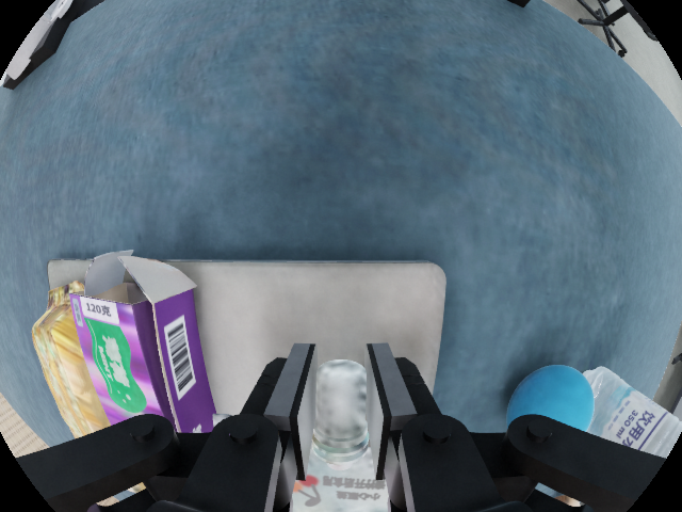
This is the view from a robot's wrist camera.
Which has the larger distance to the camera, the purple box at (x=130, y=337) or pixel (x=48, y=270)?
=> pixel (x=48, y=270)
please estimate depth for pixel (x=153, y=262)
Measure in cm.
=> ~10.5 cm
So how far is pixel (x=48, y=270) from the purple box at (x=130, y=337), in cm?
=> ~16.5 cm
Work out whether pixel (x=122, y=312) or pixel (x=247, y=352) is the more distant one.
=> pixel (x=247, y=352)
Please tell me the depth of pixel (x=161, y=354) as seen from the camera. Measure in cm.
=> ~8.5 cm
